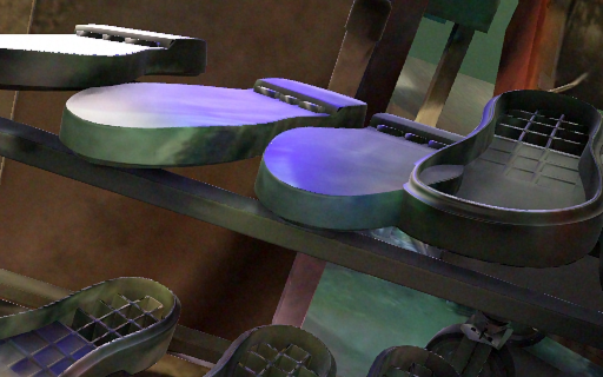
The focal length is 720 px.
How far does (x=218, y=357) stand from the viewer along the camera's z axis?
625mm

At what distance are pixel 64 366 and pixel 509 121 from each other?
1.269ft

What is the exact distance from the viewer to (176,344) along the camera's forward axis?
623mm

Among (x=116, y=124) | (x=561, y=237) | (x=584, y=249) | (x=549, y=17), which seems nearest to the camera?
(x=116, y=124)

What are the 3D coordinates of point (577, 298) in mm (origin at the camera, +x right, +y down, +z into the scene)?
(364, 145, 950)

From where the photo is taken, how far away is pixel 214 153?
40.8 cm

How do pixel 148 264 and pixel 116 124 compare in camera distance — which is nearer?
pixel 116 124

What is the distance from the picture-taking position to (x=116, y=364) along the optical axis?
0.531 m

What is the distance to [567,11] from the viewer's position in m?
1.558

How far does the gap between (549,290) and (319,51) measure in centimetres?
44.9

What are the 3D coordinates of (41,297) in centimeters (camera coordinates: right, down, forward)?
(-22.1, 9.3, 61.4)

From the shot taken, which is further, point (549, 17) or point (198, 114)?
point (549, 17)

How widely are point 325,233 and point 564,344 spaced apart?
0.691 m

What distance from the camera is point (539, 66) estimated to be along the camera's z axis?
1511 millimetres

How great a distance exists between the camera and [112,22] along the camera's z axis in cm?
78.7

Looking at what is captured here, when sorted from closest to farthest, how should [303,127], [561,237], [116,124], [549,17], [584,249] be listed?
1. [116,124]
2. [561,237]
3. [584,249]
4. [303,127]
5. [549,17]

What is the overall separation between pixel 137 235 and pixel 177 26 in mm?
264

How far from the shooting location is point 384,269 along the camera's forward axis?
0.400m

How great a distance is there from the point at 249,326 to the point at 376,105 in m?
0.347

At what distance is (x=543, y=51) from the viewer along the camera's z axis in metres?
1.518

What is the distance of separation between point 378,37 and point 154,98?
1.211 ft

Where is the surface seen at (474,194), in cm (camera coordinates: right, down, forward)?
(11.1, 0.4, 46.5)
